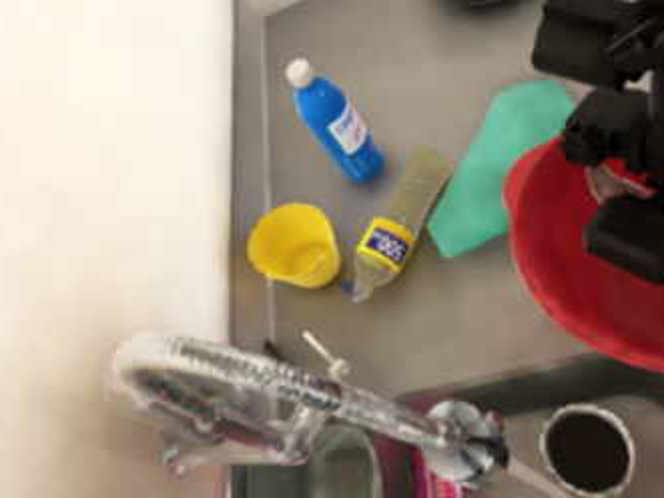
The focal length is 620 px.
Input: How wide is the blue bottle at (352, 159) from the gripper's point of view?
Output: Approximately 0.059 meters
Input: For this image, determine the depth of the yellow cup.
Output: Approximately 0.863 meters
Input: For this image, determine the depth of the blue bottle at (352, 159).
Output: Approximately 0.845 meters
